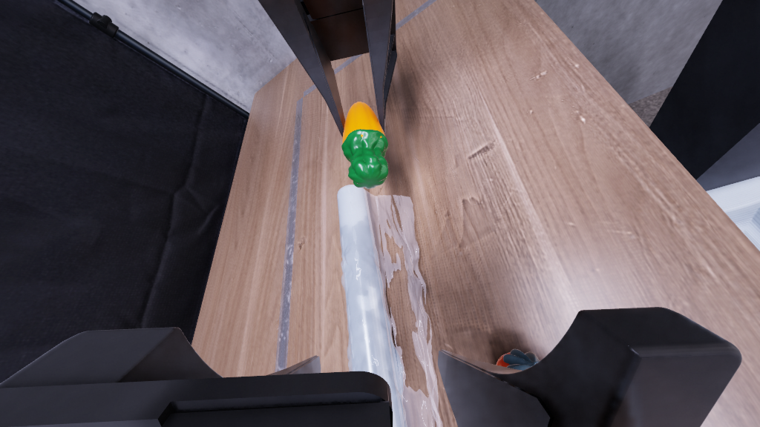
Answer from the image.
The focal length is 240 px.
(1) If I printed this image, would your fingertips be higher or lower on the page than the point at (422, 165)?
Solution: lower
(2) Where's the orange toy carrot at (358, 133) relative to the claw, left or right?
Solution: left
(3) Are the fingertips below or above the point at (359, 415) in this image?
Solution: above
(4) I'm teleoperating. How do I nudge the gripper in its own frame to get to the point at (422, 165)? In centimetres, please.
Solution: right: 6.9 centimetres, up: 8.5 centimetres and forward: 22.6 centimetres
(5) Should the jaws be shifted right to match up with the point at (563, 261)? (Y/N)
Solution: Y
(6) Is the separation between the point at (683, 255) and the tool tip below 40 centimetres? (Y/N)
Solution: Y
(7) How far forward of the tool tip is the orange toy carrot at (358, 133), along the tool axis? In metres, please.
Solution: ~0.096 metres
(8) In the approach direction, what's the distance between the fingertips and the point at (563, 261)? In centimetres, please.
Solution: ~7.3 centimetres
